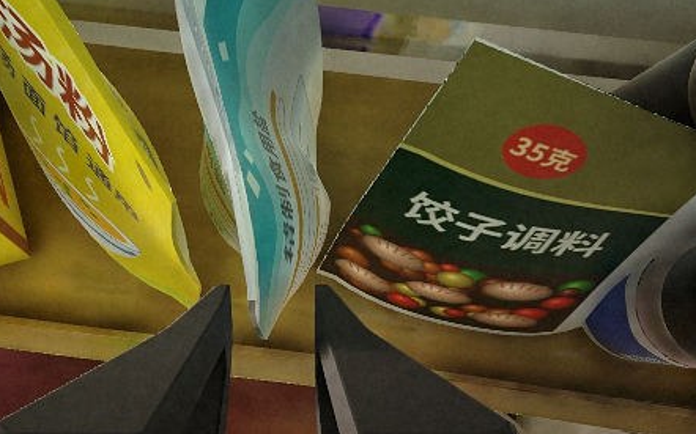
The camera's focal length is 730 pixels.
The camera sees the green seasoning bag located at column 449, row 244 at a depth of 24 cm.
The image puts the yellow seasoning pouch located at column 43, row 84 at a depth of 18 cm.
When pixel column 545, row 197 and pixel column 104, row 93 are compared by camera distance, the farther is pixel column 545, row 197.
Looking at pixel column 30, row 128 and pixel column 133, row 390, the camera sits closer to pixel column 133, row 390.
